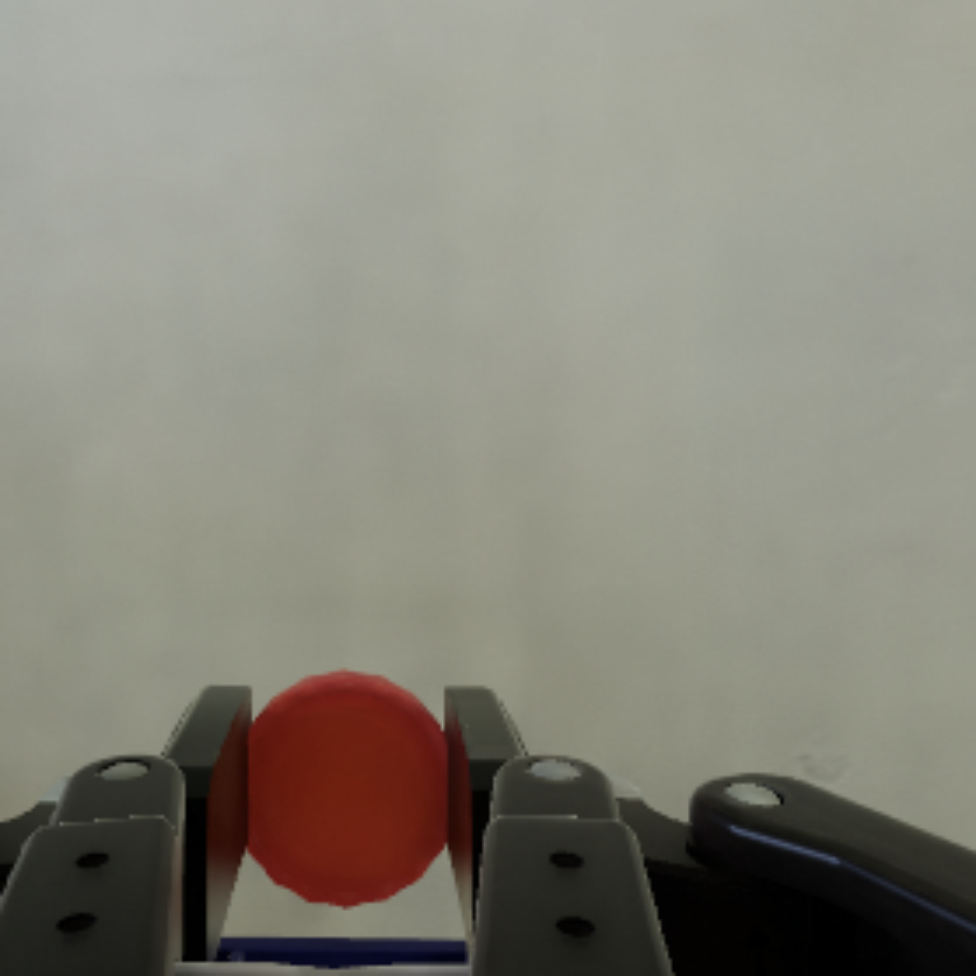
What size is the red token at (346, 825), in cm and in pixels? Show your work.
Actual span ≈ 3.4 cm
Edge pixels: (344, 909), (351, 671)
Span in the image = √((351 − 344)² + (909 − 671)²) = 238 px
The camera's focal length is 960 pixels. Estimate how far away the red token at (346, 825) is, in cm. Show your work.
Depth = focal length × actual span ÷ span in the image = 960 × 3.4 ÷ 238 = 13.7 cm
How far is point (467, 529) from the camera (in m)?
0.284
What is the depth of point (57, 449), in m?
0.304
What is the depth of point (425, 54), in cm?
29.0
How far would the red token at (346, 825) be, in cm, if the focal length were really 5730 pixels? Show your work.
Depth = focal length × actual span ÷ span in the image = 5730 × 3.4 ÷ 238 = 81.9 cm
